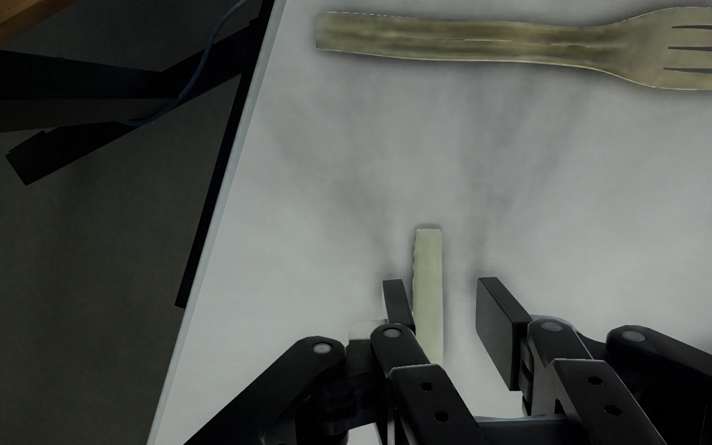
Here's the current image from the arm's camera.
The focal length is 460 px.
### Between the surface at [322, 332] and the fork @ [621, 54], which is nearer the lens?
the fork @ [621, 54]

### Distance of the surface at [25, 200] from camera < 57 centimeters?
no

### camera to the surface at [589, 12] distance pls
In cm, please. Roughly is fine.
around 15 centimeters

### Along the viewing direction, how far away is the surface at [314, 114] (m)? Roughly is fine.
around 0.16 meters

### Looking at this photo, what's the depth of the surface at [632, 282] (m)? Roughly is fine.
around 0.18 meters

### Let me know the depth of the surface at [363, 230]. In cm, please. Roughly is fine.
around 17 centimeters

